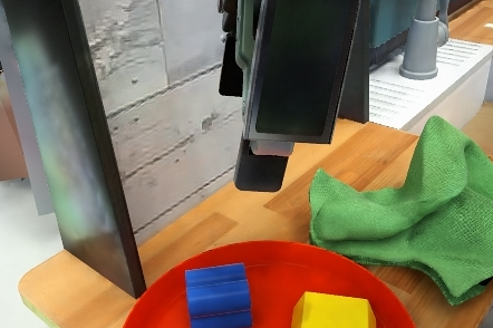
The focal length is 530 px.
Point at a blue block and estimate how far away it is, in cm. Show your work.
Location: (206, 301)
Edge pixels: (187, 303), (249, 294)
Apparent size = sqrt((249 - 187)^2 + (303 - 294)^2) = 63 px
Physical size: about 4.0 cm
Depth = focal length * physical size / apparent size = 530 * 4.0 / 63 = 33.7 cm
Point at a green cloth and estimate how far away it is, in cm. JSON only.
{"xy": [463, 221], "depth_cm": 39.4}
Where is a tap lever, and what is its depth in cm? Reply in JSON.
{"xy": [443, 13], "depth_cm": 71.3}
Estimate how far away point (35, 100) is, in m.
0.36
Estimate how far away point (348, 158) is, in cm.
53.6
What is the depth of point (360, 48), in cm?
56.1
